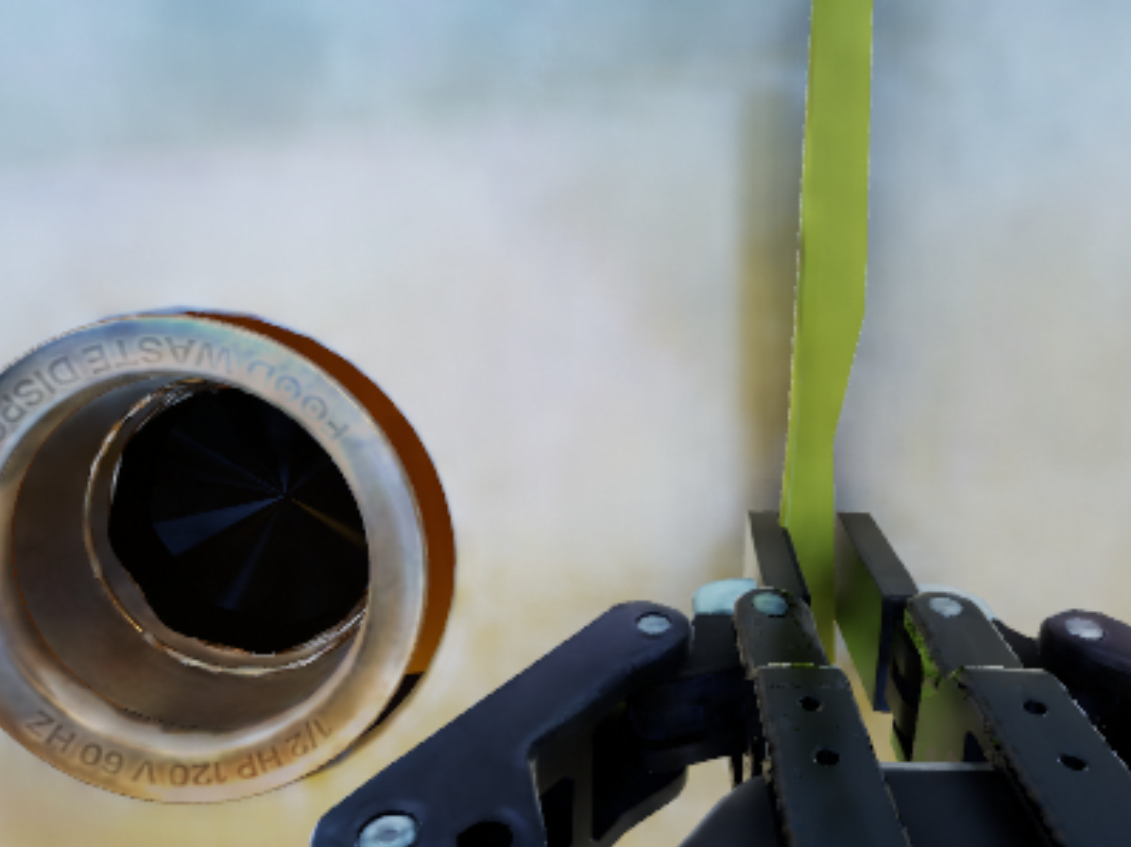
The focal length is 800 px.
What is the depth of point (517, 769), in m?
0.09
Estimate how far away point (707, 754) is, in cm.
11.9
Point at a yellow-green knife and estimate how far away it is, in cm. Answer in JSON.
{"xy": [848, 97], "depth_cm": 14.3}
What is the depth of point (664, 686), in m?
0.11
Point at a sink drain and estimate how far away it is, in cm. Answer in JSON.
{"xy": [145, 525], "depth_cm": 22.8}
